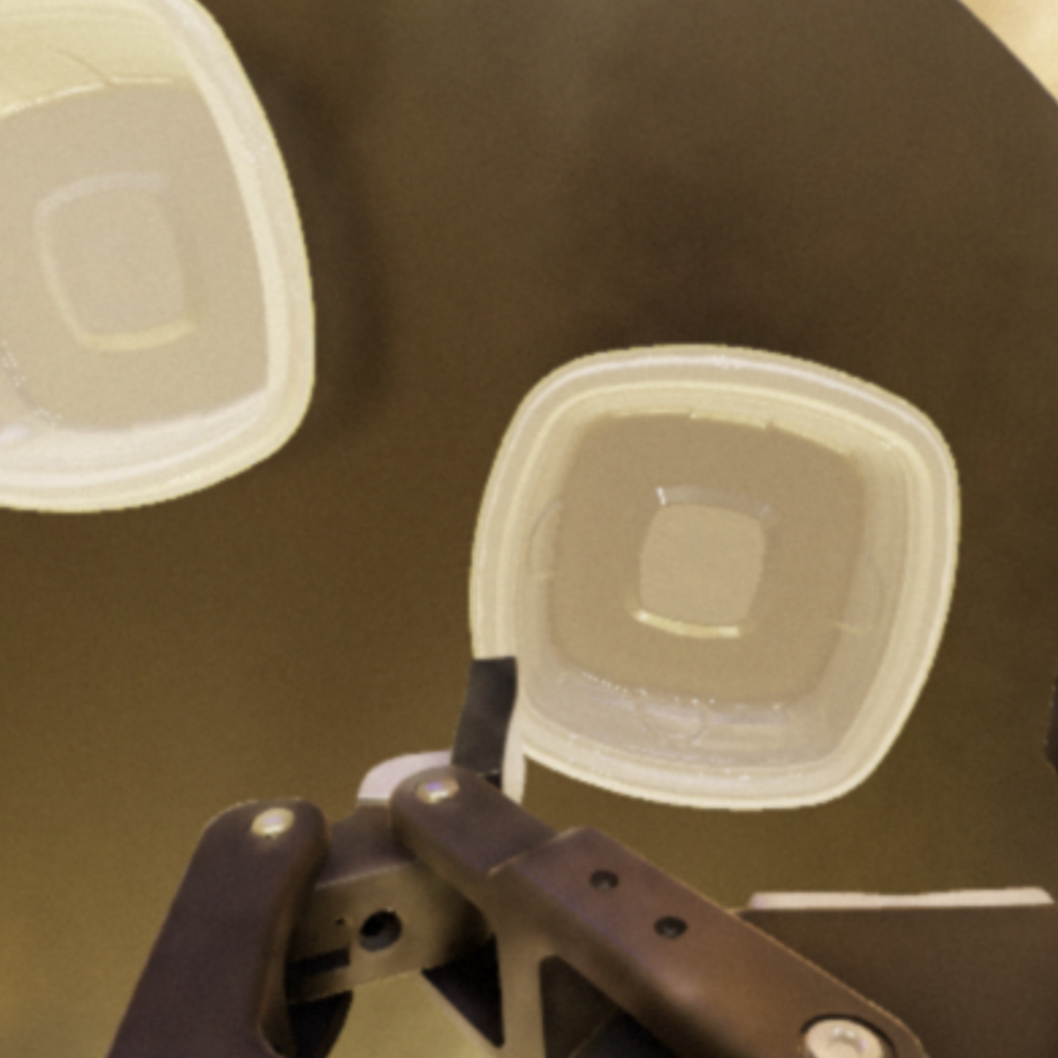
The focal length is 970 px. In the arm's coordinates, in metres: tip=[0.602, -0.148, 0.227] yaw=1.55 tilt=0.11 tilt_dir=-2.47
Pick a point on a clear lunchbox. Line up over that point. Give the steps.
Clear lunchbox: pixel (104, 267)
Going straight down, the gripper lands at: (699, 463)
Error right in the image ~ -0.235 m
Error up in the image ~ 0.084 m
Image right, in the arm's axes = (cos(yaw), sin(yaw)) = (cos(1.55), sin(1.55)) = (0.021, 1.000)
Image up, in the arm's axes = (-sin(yaw), cos(yaw)) = (-1.000, 0.021)
Move = error right * image right + error up * image up = -0.235 * (0.021, 1.000) + 0.084 * (-1.000, 0.021) = (-0.089, -0.233) m
Goal = tip + move = (0.602, -0.148) + (-0.089, -0.233) = (0.513, -0.381) m
Length of the move = sqrt((-0.089)**2 + (-0.233)**2) = 0.249 m
Lined up already (within 0.02 m)? 0.249 >= 0.02, so no
